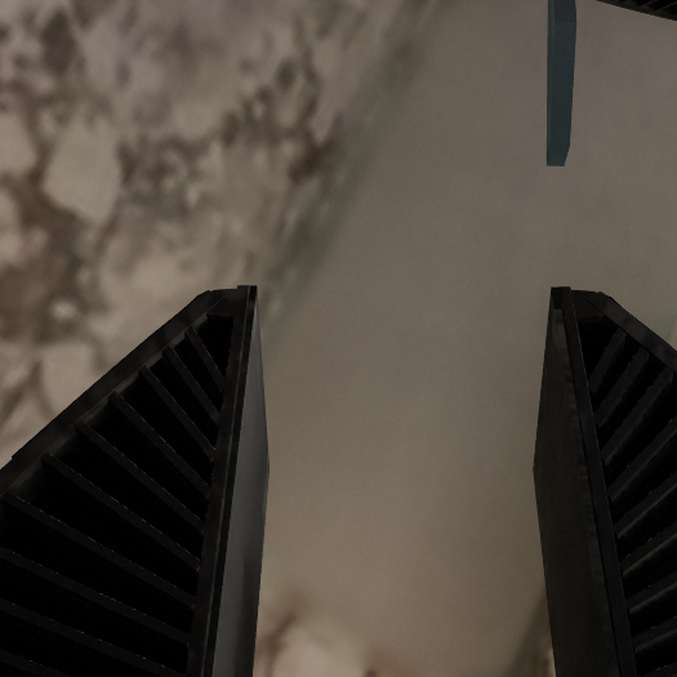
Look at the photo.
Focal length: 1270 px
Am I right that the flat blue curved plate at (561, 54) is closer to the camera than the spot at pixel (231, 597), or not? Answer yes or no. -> No.
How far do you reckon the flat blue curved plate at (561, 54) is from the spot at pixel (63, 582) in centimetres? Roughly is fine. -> About 10 centimetres.
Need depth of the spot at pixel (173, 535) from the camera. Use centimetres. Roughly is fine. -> About 10 centimetres.
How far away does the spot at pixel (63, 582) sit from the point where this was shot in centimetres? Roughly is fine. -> About 9 centimetres.
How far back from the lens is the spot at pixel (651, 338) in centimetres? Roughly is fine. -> About 11 centimetres.
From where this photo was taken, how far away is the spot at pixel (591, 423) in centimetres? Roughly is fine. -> About 10 centimetres.
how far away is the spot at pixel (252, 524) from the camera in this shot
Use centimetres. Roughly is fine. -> About 11 centimetres.
